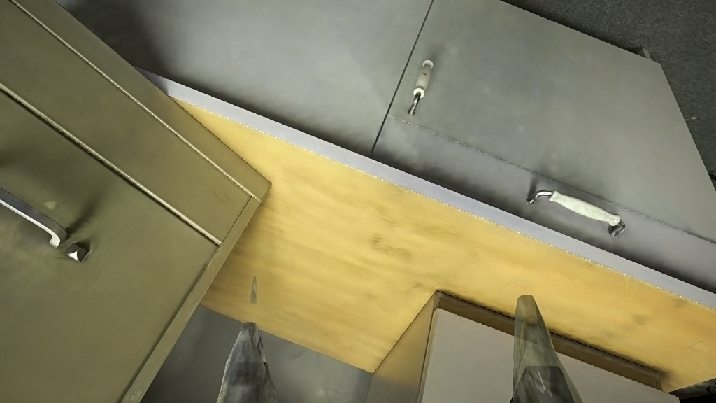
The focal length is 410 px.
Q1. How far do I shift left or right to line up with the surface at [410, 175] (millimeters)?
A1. 64 mm to the right

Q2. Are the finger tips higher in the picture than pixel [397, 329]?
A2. yes

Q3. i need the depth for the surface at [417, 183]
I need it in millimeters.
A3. about 530 mm

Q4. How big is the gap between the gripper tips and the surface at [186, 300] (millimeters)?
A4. about 396 mm

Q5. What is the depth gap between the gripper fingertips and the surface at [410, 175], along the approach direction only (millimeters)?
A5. about 373 mm

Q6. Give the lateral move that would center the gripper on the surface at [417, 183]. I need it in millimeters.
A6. 72 mm to the right

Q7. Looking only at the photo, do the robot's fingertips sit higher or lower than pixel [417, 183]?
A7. lower

